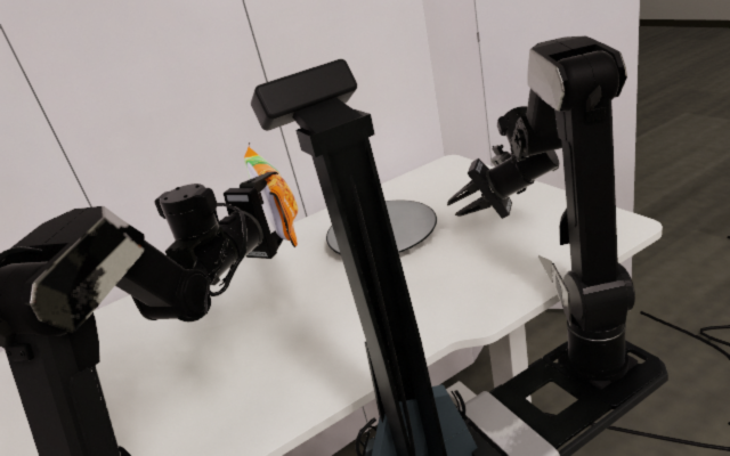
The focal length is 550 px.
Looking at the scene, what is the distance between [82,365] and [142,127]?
657 millimetres

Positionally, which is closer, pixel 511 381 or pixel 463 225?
pixel 511 381

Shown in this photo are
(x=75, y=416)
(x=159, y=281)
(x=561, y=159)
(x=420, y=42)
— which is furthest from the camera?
(x=561, y=159)

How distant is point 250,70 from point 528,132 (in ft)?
1.900

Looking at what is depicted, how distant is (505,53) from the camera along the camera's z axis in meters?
1.518

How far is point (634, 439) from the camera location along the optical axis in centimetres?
143.2

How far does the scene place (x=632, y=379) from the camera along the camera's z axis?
31.56 inches

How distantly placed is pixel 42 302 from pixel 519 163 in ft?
2.366

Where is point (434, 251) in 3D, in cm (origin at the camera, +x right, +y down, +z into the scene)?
(12.8, 4.3, 101.0)

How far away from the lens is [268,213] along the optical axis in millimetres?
844

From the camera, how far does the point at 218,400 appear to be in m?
0.780

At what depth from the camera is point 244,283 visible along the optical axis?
1.050 metres

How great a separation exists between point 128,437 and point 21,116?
1.866 feet

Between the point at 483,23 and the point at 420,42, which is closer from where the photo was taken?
the point at 420,42

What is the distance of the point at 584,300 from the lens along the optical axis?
0.745 metres

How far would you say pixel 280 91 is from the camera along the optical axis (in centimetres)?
49.1

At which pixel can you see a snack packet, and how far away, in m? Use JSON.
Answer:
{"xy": [275, 205], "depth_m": 0.791}

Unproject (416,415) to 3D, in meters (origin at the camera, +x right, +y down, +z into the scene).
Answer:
(0.063, 0.229, 0.666)
